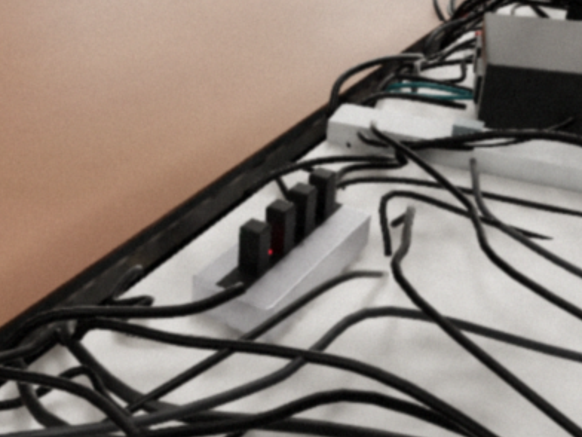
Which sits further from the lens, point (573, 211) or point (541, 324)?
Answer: Point (573, 211)
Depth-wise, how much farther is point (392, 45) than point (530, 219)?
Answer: 24.1 centimetres
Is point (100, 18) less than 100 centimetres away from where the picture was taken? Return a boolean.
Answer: True
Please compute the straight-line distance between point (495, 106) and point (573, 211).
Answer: 10.8 centimetres
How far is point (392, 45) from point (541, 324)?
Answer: 38.1 centimetres
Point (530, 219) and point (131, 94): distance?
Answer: 28.0 centimetres
